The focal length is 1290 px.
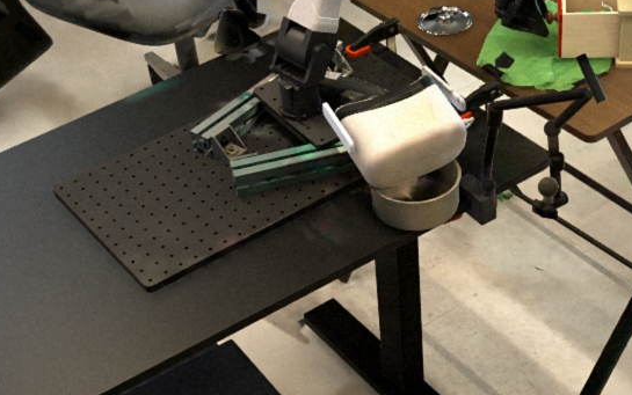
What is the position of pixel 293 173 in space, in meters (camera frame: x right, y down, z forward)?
(-0.033, -0.037, 1.953)

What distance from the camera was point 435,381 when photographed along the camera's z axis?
2.602 m

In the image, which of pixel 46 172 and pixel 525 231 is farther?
pixel 525 231

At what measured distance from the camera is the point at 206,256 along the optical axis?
6.038 ft

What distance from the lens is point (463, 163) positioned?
6.490 ft

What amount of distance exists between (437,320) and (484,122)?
777mm

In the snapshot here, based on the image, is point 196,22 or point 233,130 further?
point 196,22

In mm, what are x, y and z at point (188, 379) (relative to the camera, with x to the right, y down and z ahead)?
(-226, 323, 2288)

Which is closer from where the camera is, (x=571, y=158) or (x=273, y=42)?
(x=273, y=42)

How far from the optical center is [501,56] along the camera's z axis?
5.821 ft

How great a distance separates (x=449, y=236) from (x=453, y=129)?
3.699 ft

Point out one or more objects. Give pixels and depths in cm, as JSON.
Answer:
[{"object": "silver lid", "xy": [448, 26], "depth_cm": 229.2}]

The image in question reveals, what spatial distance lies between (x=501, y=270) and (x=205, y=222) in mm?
1100

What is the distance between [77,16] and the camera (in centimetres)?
287.3

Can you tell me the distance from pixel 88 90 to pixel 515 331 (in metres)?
1.473

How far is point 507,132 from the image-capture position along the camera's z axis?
2.031 m

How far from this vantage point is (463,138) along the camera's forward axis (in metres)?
1.855

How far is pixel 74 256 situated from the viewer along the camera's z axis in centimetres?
188.3
